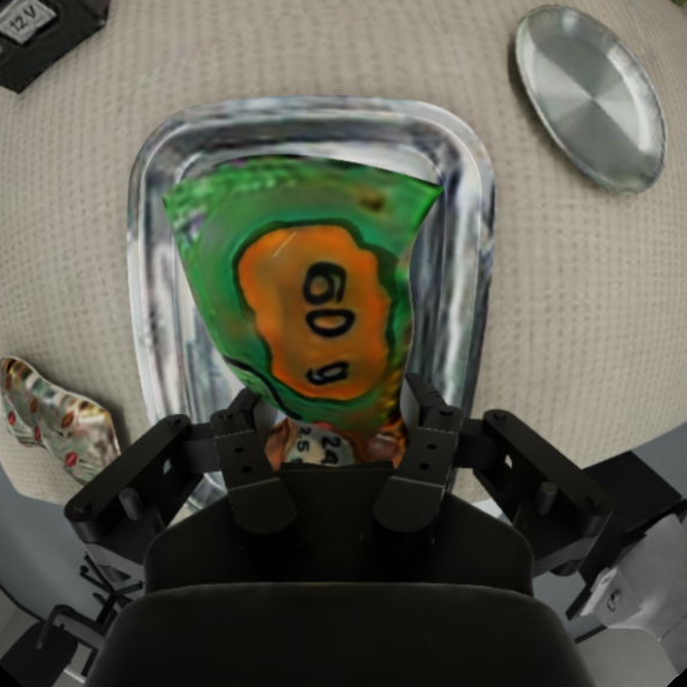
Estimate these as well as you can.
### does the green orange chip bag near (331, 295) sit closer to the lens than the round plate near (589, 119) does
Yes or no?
yes

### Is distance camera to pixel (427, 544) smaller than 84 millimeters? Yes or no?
yes

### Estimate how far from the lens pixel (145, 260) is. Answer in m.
0.153 meters from the camera.

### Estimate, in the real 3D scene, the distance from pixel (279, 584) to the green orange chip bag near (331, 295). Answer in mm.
Around 85 millimeters.

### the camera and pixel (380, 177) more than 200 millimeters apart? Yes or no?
no

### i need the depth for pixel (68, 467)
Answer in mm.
That's 178 millimeters.

